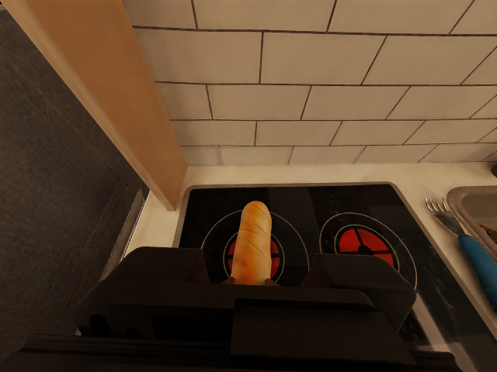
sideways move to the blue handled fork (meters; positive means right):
0.216
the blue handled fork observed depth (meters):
0.153
